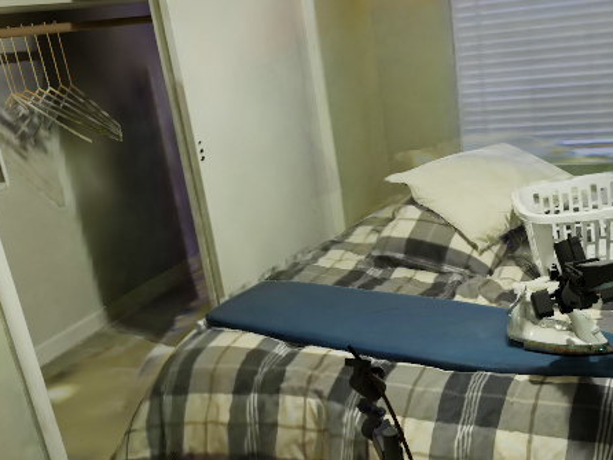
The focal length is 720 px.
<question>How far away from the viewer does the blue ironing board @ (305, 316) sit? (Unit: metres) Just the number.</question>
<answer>2.09</answer>
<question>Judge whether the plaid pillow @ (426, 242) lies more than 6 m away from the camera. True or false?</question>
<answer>False</answer>
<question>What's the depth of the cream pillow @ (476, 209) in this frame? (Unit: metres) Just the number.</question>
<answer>2.40</answer>
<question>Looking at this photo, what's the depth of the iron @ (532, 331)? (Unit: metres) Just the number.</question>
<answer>1.71</answer>
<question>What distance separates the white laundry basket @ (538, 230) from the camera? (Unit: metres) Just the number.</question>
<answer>2.14</answer>
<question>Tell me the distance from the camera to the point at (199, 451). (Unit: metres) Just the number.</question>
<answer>1.93</answer>
